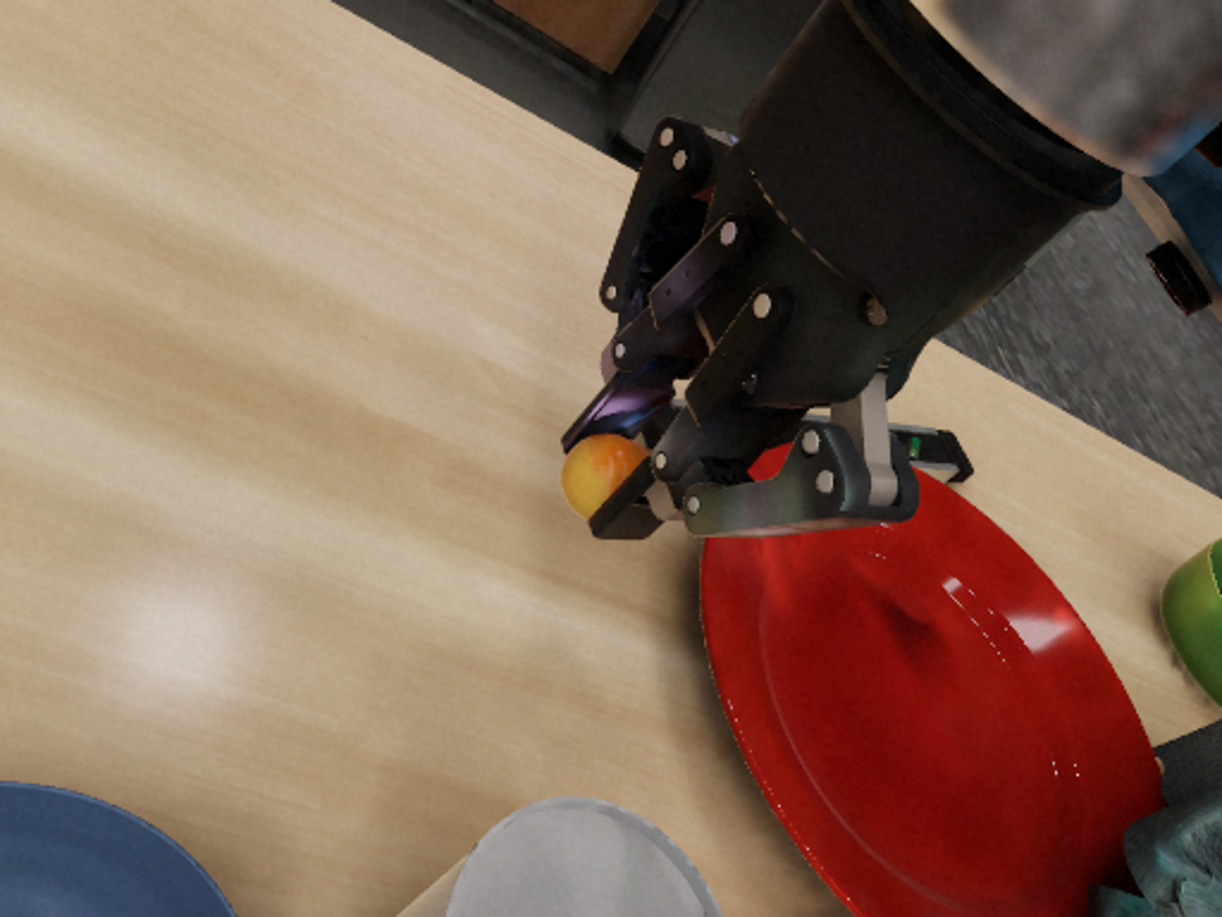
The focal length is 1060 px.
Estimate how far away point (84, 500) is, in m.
0.330
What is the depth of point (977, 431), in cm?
67.5
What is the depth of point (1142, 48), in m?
0.185
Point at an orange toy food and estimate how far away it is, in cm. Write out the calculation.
Pixel: (590, 457)
Opposite edges: (565, 499), (625, 437)
Span in the image = sqrt((625 - 565)^2 + (499 - 437)^2) = 86 px
Real span: about 2.7 cm
Distance from the camera = focal length * real span / span in the image = 1060 * 2.7 / 86 = 33.3 cm
